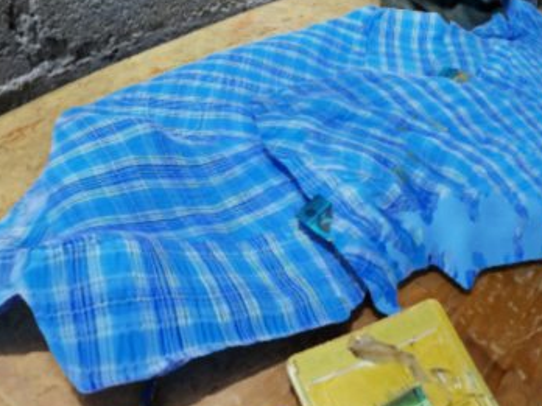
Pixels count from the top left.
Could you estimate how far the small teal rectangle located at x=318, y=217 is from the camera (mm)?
292mm
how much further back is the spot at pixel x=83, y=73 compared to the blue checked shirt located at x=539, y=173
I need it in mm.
77mm
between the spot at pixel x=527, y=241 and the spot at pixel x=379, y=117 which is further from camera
The spot at pixel x=379, y=117
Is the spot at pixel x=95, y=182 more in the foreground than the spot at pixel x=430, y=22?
Yep
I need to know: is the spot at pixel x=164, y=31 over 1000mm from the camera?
Nope
